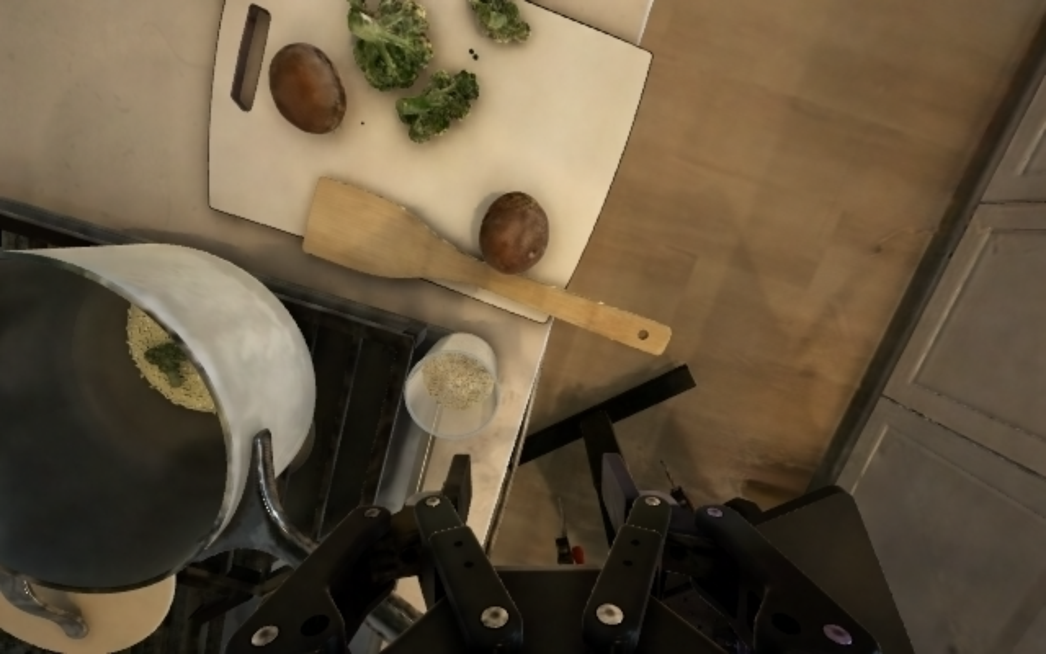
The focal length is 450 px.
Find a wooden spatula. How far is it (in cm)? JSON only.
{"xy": [386, 239], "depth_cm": 35.2}
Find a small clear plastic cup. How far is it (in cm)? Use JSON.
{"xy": [453, 422], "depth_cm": 35.4}
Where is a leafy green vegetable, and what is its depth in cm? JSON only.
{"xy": [401, 26], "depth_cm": 30.8}
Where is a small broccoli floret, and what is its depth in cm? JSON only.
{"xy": [497, 22], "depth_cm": 30.6}
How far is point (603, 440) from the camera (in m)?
1.139
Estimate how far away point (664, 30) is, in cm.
115.6
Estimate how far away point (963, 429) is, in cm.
100.1
